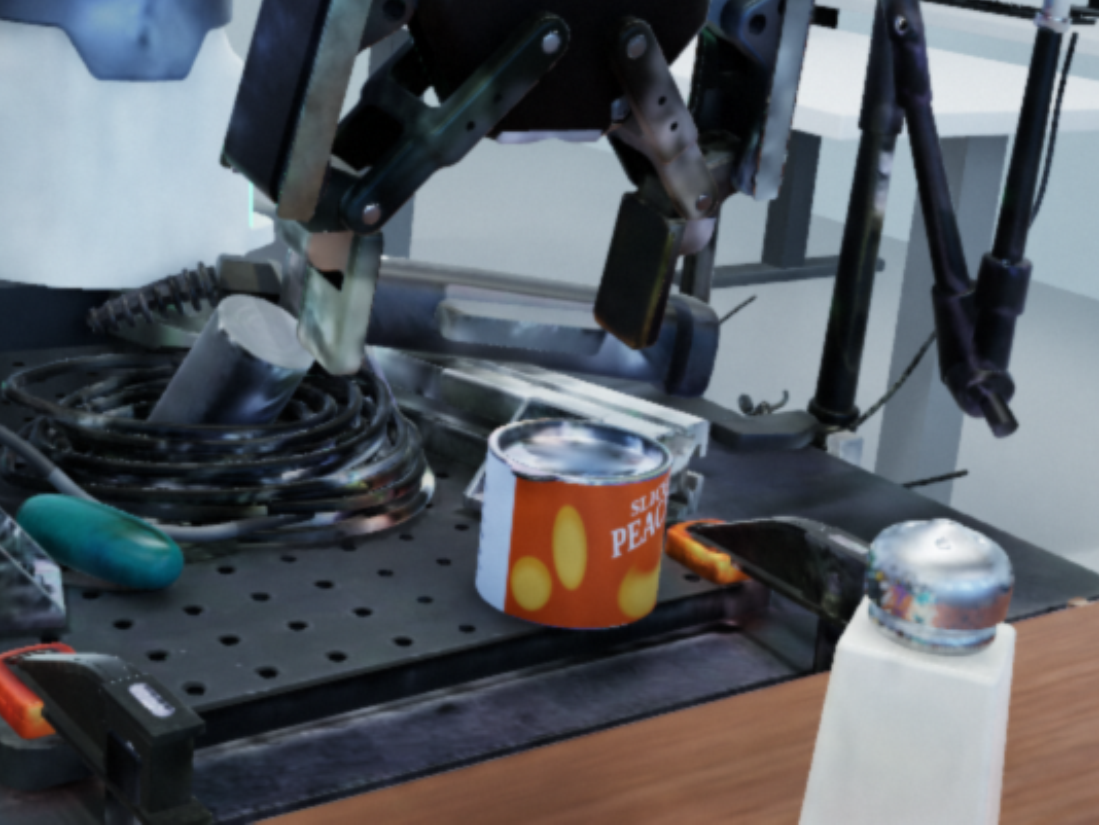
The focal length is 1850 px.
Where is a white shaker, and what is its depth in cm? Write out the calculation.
Pixel: (912, 679)
Edges: (831, 668), (1010, 684)
Span in the image = √((1010 - 831)² + (684 - 668)²) = 180 px
True span ≈ 3.3 cm
Depth = focal length × true span / span in the image = 1850 × 3.3 / 180 = 33.9 cm
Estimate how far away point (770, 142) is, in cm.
48.3
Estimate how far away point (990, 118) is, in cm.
217.2
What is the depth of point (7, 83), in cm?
75.5
